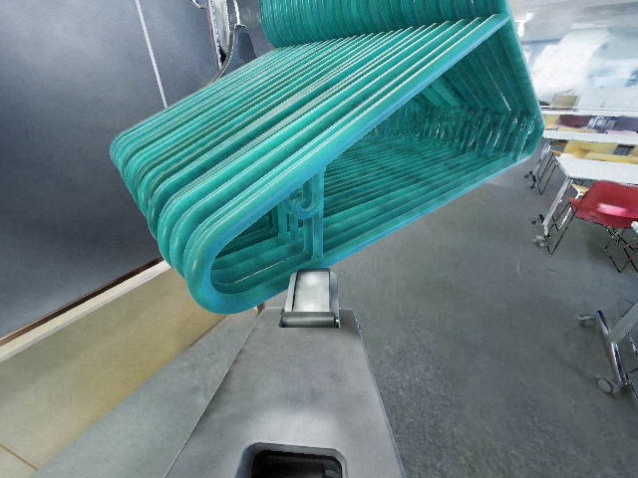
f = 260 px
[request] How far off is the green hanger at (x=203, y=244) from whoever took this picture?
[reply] 8.9 centimeters
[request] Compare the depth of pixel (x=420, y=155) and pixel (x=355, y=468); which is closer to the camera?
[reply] Pixel (x=355, y=468)
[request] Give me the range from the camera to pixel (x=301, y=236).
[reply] 15.9 centimeters
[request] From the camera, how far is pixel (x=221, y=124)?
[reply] 17.1 centimeters
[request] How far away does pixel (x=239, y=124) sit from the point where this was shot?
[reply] 16.3 centimeters
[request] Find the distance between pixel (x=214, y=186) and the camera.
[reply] 11.1 centimeters
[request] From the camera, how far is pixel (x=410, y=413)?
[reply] 134.3 centimeters
